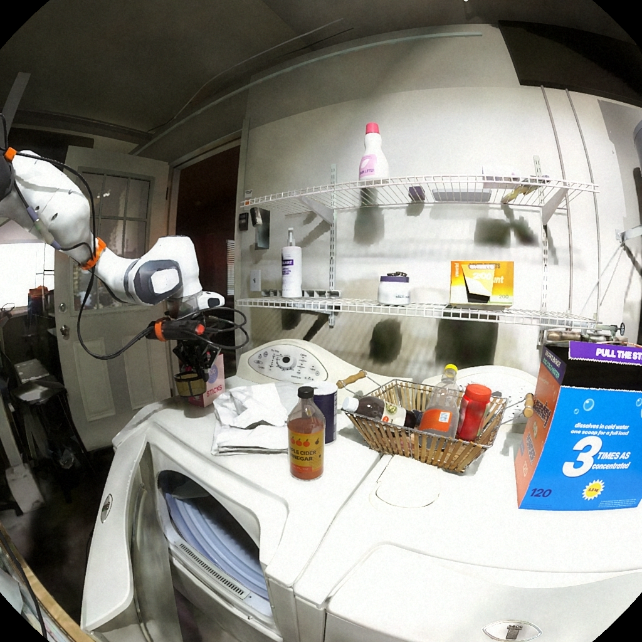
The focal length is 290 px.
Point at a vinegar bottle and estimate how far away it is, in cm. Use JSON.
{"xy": [305, 468], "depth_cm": 49.1}
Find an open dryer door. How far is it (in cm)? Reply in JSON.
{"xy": [125, 558], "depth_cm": 25.8}
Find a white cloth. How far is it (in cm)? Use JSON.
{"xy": [256, 405], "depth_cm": 66.8}
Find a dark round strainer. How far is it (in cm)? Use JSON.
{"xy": [187, 380], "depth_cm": 63.9}
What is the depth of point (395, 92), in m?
0.979
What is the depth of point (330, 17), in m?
0.841
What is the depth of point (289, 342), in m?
1.050
